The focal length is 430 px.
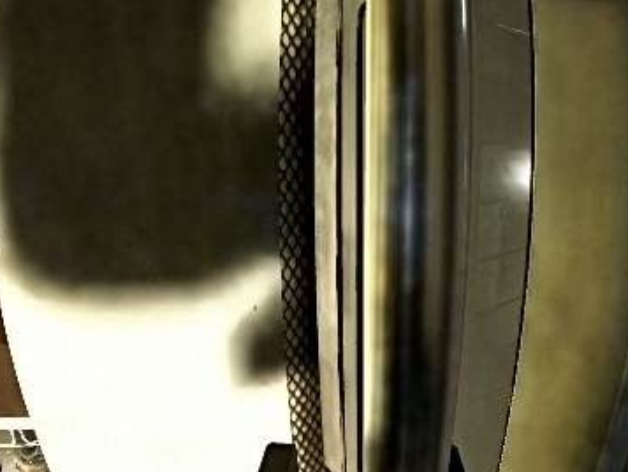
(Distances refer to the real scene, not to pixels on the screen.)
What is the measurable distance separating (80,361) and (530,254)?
10.52 inches

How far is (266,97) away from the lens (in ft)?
0.89

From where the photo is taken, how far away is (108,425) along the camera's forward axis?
0.26 metres

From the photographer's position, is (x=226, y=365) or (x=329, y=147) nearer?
(x=329, y=147)

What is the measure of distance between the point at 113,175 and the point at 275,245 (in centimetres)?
11.6

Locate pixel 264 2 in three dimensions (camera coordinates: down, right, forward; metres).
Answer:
(-0.151, -0.036, 0.256)

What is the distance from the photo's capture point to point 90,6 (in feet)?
0.69

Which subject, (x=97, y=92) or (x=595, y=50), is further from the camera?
(x=97, y=92)

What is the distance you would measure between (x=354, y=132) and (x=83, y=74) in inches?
6.36

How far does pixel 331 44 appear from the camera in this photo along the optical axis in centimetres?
23.0

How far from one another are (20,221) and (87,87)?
0.287ft

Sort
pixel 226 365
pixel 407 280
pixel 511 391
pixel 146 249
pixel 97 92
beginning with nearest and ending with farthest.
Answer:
pixel 407 280
pixel 511 391
pixel 97 92
pixel 146 249
pixel 226 365

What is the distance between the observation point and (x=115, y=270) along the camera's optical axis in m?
0.25

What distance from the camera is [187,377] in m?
0.28

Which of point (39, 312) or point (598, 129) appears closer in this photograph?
point (598, 129)

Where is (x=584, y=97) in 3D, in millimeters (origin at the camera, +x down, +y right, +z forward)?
(-25, 51, 68)

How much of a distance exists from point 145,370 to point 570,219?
27.0 cm

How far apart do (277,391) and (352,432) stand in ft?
0.26

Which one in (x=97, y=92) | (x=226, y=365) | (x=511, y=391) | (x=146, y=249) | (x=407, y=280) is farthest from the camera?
(x=226, y=365)

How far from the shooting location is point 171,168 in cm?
25.4

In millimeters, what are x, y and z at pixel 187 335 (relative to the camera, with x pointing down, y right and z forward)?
(67, -85, 279)

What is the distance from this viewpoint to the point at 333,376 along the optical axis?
280 millimetres

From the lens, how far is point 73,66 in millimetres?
213
